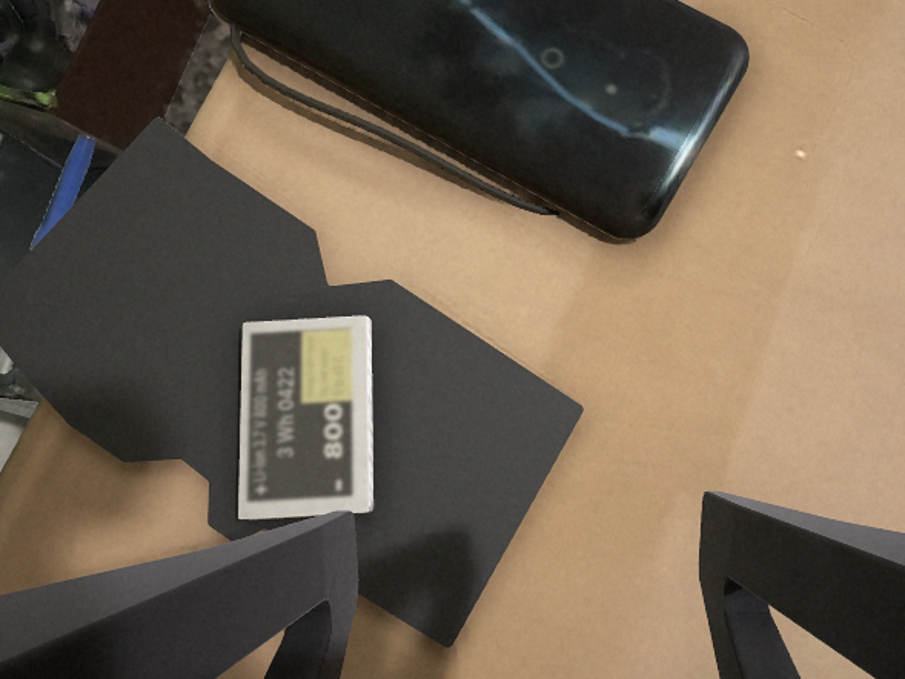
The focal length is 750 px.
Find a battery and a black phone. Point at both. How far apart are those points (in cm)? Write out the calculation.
Battery: at (289, 389), depth ≈ 19.3 cm
Black phone: at (524, 72), depth ≈ 20.9 cm
Offset across the image ≈ 10.6 cm
Depth offset = 20.9 − 19.3 = 1.6 cm
Total distance = √(offset across the image² + depth offset²) = √(10.6² + 1.6²) = 10.7 cm
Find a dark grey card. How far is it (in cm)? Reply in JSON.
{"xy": [149, 232], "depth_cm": 20.8}
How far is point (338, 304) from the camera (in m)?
0.203
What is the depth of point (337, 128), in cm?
21.6
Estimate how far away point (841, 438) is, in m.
0.197
